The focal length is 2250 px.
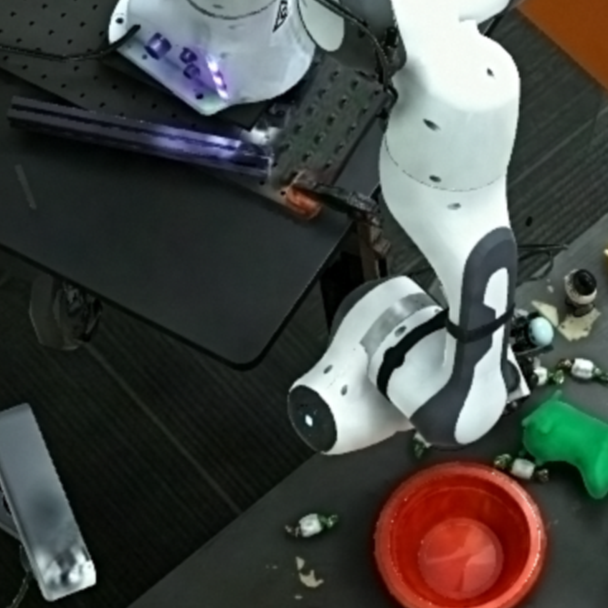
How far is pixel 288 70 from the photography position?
2.372m

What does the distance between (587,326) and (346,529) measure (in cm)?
35.4

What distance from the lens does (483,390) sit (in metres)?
2.057

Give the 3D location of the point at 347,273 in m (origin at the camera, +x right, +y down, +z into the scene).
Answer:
(0.052, -0.037, 2.697)

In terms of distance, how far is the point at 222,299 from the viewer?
2.333m

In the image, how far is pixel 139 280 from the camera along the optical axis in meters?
2.352

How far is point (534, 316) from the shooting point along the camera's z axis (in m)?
2.374

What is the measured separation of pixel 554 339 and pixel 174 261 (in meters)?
0.437

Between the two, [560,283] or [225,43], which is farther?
[560,283]

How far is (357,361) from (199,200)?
1.181 feet

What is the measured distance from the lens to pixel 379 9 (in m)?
1.818

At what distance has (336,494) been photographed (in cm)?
242.0

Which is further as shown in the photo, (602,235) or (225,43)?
(602,235)

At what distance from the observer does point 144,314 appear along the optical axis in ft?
7.658

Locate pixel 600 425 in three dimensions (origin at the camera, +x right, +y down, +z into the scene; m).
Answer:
(0.314, 0.129, 2.382)

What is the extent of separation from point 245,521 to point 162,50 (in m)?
0.508
